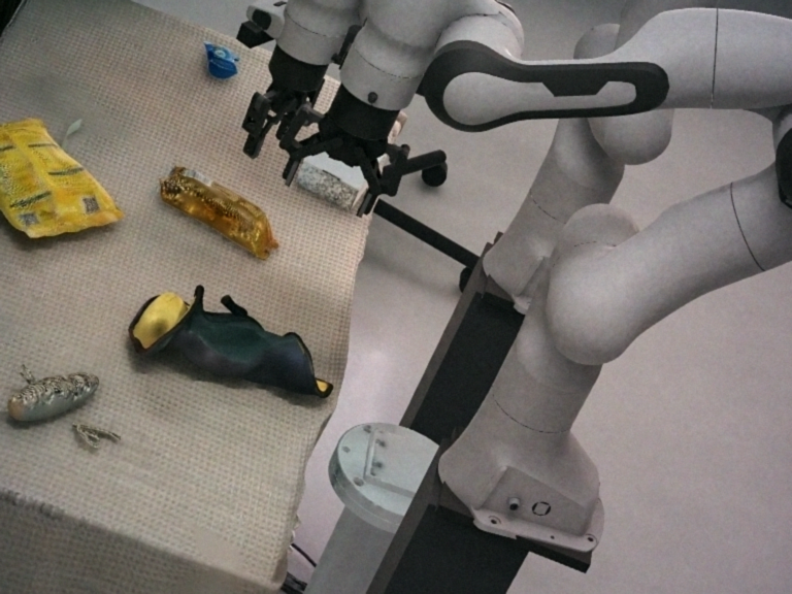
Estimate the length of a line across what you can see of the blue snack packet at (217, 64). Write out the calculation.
True span ~ 4.9 cm
Edge pixels: (214, 77), (223, 46)
Apparent span = sqrt((223 - 214)**2 + (77 - 46)**2) = 32 px
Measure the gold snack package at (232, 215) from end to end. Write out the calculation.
True span ~ 17.9 cm
Edge pixels: (167, 178), (279, 243)
Apparent span = sqrt((279 - 167)**2 + (243 - 178)**2) = 129 px
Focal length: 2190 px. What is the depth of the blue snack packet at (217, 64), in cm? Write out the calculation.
Depth = focal length * true span / apparent span = 2190 * 4.9 / 32 = 335.3 cm
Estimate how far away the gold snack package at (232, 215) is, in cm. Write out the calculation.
Depth = focal length * true span / apparent span = 2190 * 17.9 / 129 = 303.9 cm
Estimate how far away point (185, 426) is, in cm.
265.9
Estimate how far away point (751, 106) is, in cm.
240.5
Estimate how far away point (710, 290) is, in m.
2.533
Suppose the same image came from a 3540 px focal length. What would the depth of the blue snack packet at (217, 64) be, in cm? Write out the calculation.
Depth = focal length * true span / apparent span = 3540 * 4.9 / 32 = 542.1 cm
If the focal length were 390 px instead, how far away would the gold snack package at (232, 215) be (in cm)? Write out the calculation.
Depth = focal length * true span / apparent span = 390 * 17.9 / 129 = 54.1 cm
